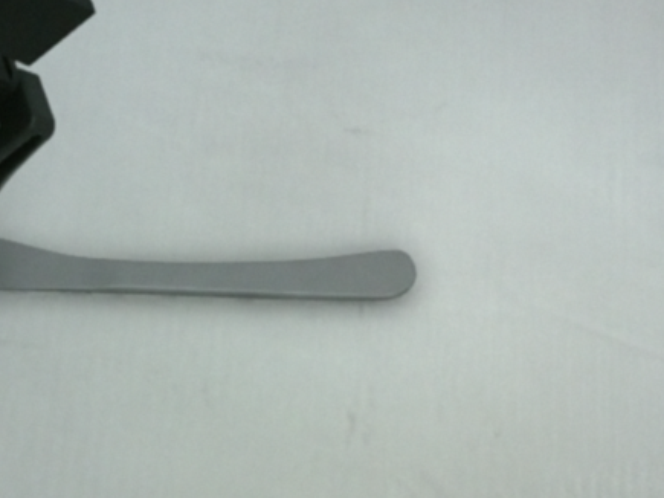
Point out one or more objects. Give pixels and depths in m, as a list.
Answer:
- grey table knife (342,271): 0.801 m

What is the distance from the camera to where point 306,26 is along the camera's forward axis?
86.9 centimetres

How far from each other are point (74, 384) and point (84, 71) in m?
0.13

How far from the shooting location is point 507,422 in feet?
2.59

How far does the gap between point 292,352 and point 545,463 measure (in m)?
0.09

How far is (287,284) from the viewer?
79.2 cm

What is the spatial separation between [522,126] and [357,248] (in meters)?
0.09

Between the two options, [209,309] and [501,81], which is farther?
[501,81]

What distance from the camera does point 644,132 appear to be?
880 millimetres

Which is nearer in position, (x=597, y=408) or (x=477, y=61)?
(x=597, y=408)

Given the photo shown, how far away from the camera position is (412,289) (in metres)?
0.81

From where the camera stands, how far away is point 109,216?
0.80 m

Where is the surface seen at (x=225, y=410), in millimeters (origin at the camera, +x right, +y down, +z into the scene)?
(-35, 53, 765)

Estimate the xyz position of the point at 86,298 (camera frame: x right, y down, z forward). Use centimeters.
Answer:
(-8.2, 1.7, 77.6)

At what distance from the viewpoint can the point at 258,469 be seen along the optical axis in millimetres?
755

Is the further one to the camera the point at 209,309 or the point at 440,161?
the point at 440,161

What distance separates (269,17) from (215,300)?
0.13 m

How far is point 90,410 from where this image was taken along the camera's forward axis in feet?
2.47
